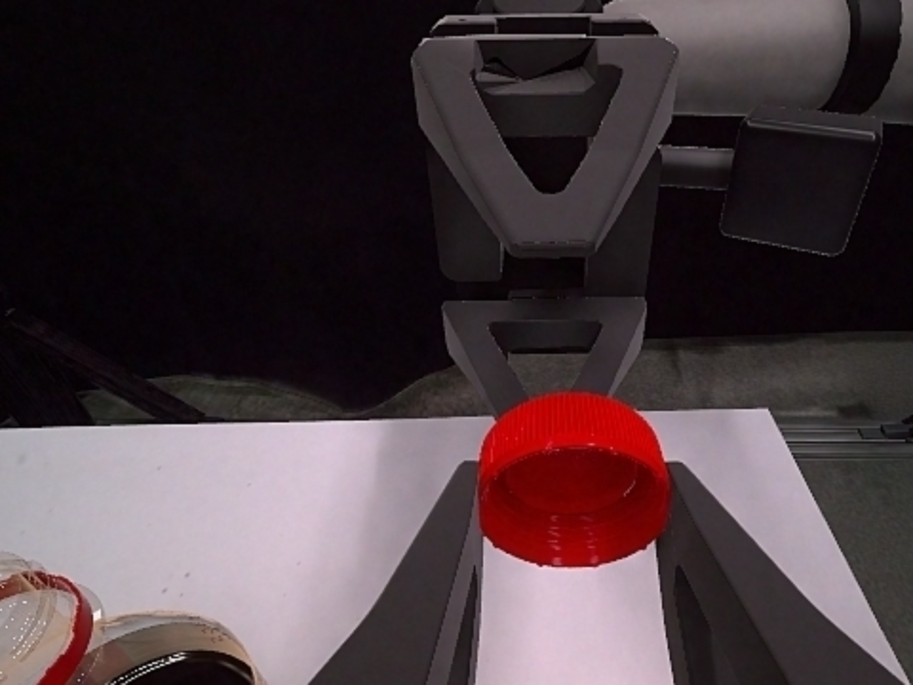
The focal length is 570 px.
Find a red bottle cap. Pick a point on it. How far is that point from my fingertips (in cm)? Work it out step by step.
Where the fingertips would meet: pixel (569, 484), depth: about 9.3 cm
Red bottle cap: pixel (558, 467), depth: about 9.5 cm
Forward = object depth - fingertip depth = 9.5 - 9.3 = 0.2 cm
Right of the fingertips: about -0.2 cm
Down from the fingertips: about -0.2 cm
Straight-line distance = sqrt(forward^2 + right^2 + down^2) = sqrt(0.2^2 + (-0.2)^2 + (-0.2)^2) = 0.3 cm
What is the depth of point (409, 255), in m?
1.148
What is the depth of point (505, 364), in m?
0.159
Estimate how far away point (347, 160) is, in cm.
94.8
